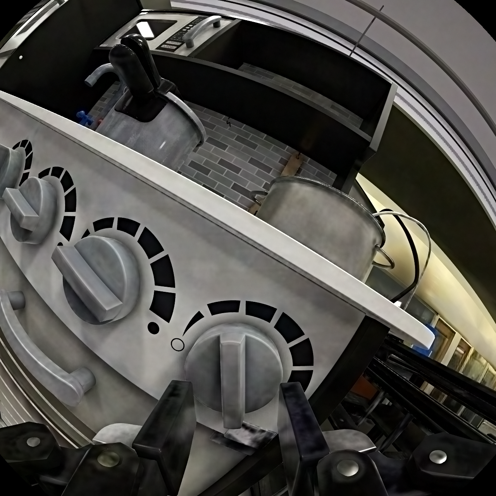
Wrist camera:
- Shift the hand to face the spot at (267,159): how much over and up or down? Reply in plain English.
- 1.5 inches to the right and 9.2 inches up, then it's aligned.
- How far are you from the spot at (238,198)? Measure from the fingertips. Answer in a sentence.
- I'd put it at 13.0 inches.
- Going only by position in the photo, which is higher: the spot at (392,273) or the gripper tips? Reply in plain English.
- In the photo, the spot at (392,273) appears higher than the gripper tips.
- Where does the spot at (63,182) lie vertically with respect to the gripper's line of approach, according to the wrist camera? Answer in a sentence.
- Go 3.8 inches up.
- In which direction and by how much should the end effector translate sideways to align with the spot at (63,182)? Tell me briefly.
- Maybe 4.0 inches to the left.
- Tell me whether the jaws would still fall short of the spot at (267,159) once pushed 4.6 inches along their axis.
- yes
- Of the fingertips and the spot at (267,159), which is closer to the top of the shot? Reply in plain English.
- The spot at (267,159) is closer to the top edge than the fingertips.
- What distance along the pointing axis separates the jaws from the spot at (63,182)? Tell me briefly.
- 0.8 inches along the approach axis.
